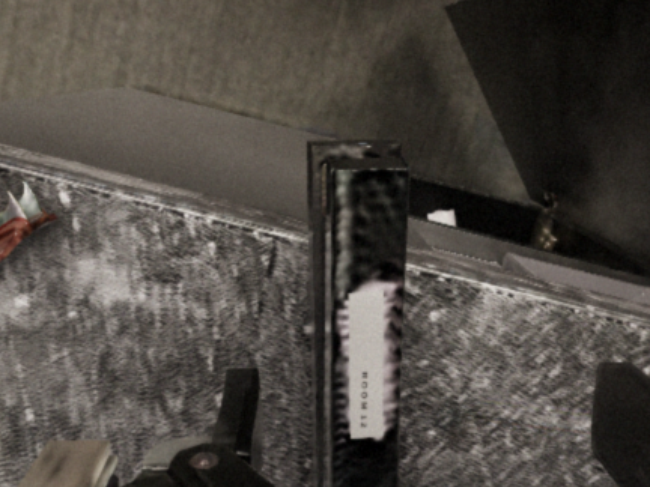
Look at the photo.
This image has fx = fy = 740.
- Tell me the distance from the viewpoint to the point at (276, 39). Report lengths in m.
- approximately 1.113 meters
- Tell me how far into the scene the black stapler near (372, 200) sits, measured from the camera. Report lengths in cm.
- approximately 24.1 centimeters
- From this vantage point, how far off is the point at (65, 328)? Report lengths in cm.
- approximately 30.3 centimeters
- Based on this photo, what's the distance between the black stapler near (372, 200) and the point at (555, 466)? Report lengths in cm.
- approximately 16.9 centimeters
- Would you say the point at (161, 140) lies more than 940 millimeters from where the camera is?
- no
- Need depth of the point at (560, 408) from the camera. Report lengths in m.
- approximately 0.325 meters
